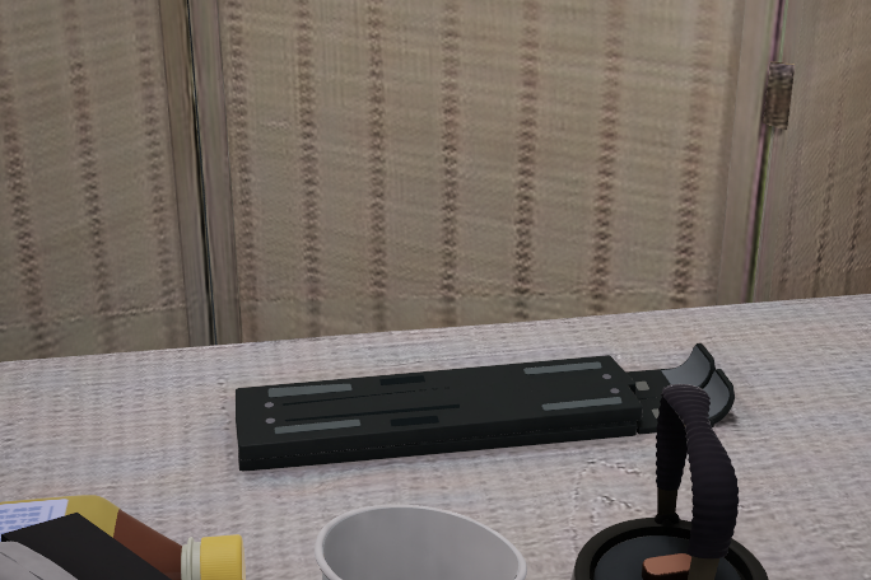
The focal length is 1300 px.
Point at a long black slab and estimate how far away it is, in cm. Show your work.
Location: (327, 408)
Edges: (237, 431), (732, 383)
Span in pixels = √((732 − 237)² + (431 − 383)²) = 497 px
Actual span ≈ 27.8 cm
Depth = focal length × actual span ÷ span in pixels = 1300 × 27.8 ÷ 497 = 72.7 cm
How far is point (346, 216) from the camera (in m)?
1.11
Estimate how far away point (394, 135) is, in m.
1.06
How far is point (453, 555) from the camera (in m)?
0.50
